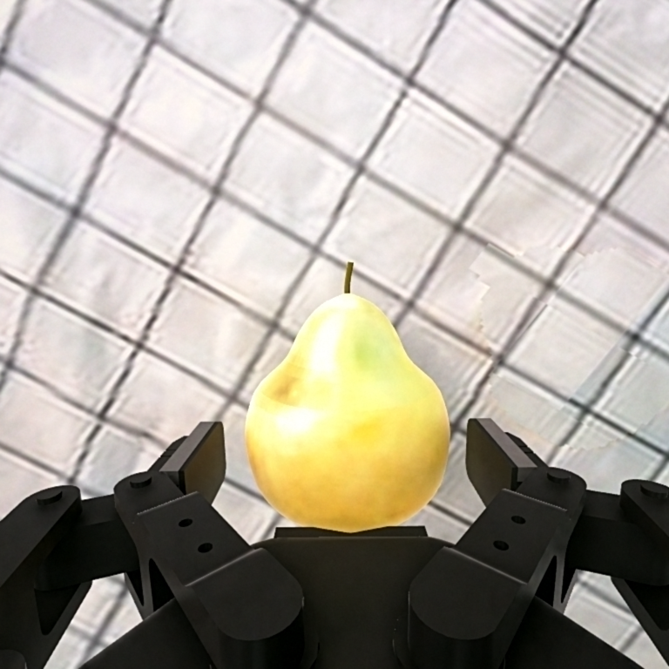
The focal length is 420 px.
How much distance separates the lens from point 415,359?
0.617 ft

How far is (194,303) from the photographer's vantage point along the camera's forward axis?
0.184m

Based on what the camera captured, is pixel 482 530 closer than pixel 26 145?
Yes

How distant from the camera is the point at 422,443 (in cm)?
12.6

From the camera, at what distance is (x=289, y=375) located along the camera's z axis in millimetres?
136

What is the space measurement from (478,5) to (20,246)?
0.699 ft

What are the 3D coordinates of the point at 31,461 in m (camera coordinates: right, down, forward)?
(-0.144, 0.060, 0.198)

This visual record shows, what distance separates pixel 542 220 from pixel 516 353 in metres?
0.058

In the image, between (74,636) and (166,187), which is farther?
(74,636)

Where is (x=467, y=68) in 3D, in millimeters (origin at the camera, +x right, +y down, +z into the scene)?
(53, -107, 166)

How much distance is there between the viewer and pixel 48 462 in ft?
0.650

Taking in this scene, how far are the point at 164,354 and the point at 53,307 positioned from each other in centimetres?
5.2

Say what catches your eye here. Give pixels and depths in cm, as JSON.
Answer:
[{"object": "yellow fruit", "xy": [379, 421], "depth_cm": 12.1}]

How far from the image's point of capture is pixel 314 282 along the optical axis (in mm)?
182

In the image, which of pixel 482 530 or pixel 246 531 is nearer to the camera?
pixel 482 530

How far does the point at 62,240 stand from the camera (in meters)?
0.179

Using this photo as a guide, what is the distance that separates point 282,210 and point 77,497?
127mm

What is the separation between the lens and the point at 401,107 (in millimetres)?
169
